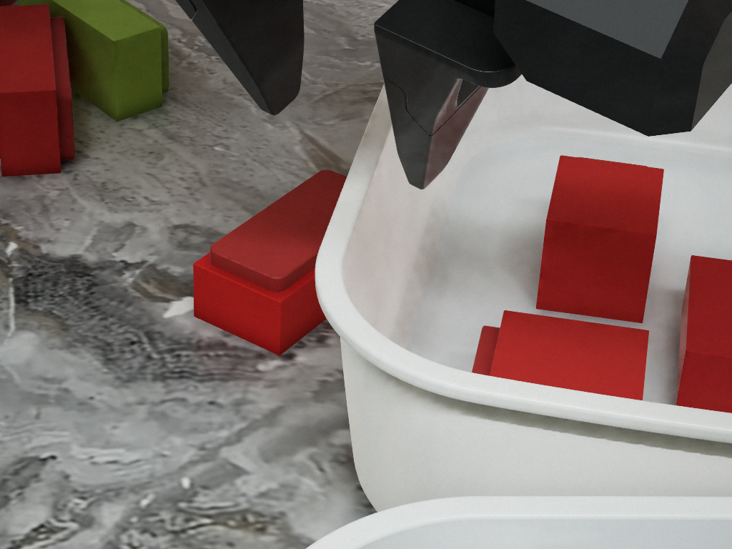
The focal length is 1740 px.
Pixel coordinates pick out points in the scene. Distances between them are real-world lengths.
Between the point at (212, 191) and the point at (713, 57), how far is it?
28.9 centimeters
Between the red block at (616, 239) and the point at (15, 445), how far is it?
17.8 centimeters
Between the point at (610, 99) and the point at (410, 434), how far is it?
11.8 centimeters
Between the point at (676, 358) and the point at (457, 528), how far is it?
17.2 centimeters
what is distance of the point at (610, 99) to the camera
30.9 centimeters
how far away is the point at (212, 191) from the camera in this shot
56.8 centimeters
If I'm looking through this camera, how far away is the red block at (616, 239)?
49.8 centimeters
